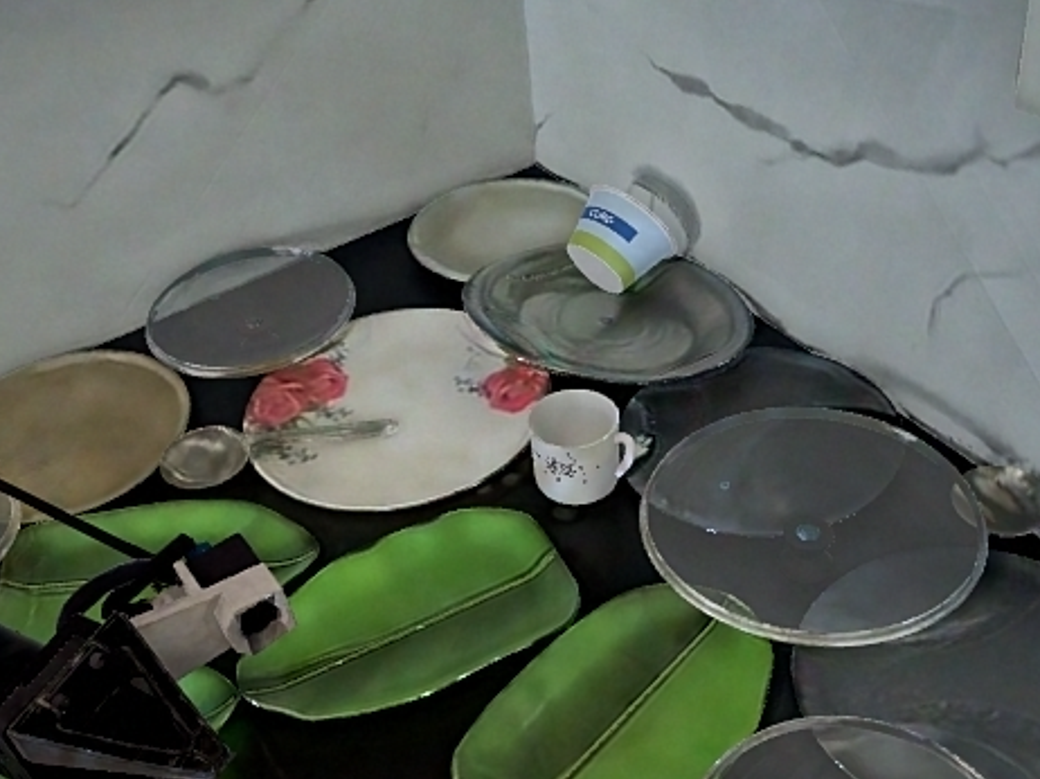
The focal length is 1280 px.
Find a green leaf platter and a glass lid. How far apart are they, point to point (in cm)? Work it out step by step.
Green leaf platter: at (343, 656), depth ≈ 89.1 cm
Glass lid: at (816, 539), depth ≈ 87.9 cm
Gap in the image plane ≈ 33.7 cm
Depth gap = 89.1 - 87.9 = 1.2 cm
Total distance = sqrt(gap in the image plane^2 + depth gap^2) = sqrt(33.7^2 + 1.2^2) = 33.7 cm
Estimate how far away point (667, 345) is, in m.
1.108
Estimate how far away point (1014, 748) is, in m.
0.778
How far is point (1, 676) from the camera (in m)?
0.541
